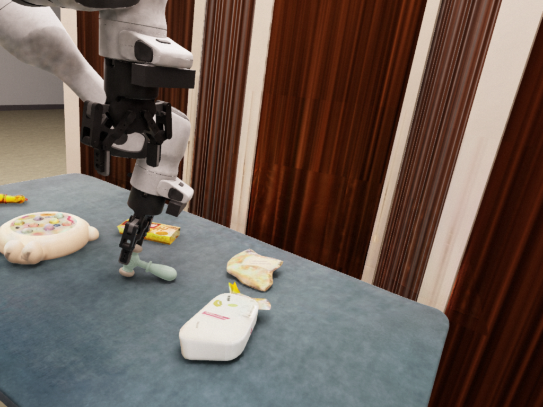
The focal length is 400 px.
Input: How far apart, point to point, are point (x=524, y=183) and the light green toy hammer at (x=166, y=274)?
A) 40.1cm B) 85.4cm
Output: B
Input: How far is point (x=467, y=91) from me, looking through this camera?
A) 165.9cm B) 61.8cm C) 271.7cm D) 101.2cm
Output: D
Input: What's the range from the camera to the light green toy hammer at (x=166, y=274)?
A) 405.6cm B) 89.0cm C) 190.0cm
Output: B
Input: What's the distance from my viewpoint to point (x=152, y=207)?
A) 82.7cm B) 155.2cm
Output: A
Input: Depth to point (x=261, y=47), please.
A) 271.7cm B) 127.1cm
Output: B
Input: How far into the scene is point (x=524, y=183), counting from the camera?
A) 156.8cm B) 265.1cm C) 92.8cm D) 54.9cm
Output: C
